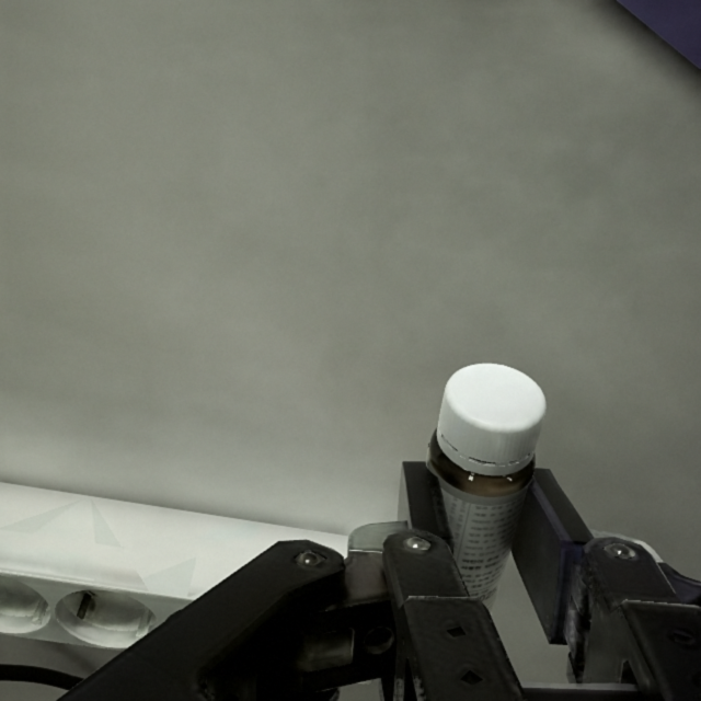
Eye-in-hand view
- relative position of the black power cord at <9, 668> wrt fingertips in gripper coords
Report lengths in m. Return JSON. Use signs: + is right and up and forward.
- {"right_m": -0.189, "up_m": -0.152, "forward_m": 0.138}
